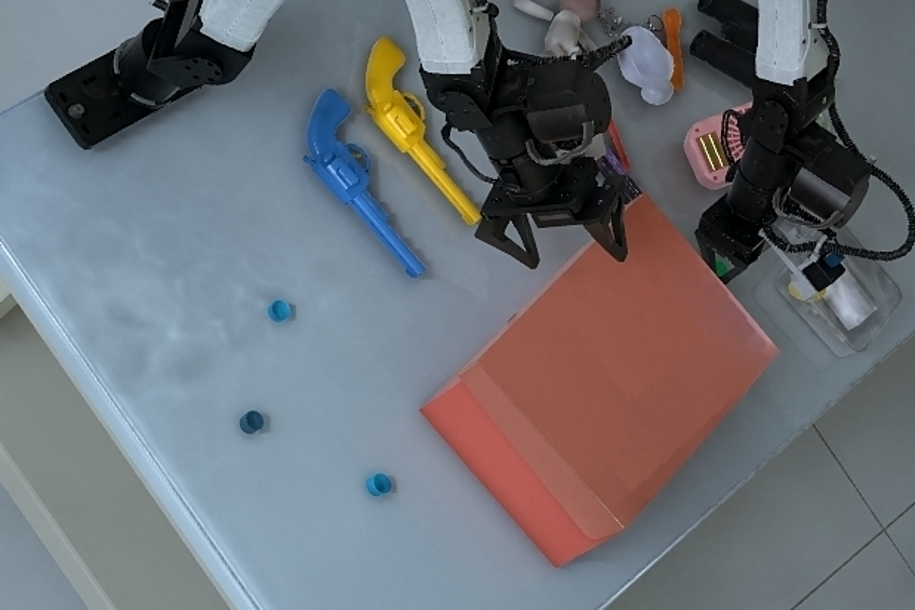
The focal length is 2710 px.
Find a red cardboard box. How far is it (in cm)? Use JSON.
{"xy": [598, 357], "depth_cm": 257.5}
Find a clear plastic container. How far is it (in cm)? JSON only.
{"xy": [816, 323], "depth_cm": 290.7}
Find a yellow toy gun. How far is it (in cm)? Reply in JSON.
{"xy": [412, 141], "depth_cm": 268.3}
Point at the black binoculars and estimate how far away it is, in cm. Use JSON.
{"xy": [735, 24], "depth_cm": 299.8}
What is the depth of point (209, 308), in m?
2.493
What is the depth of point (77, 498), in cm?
270.4
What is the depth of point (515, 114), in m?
2.461
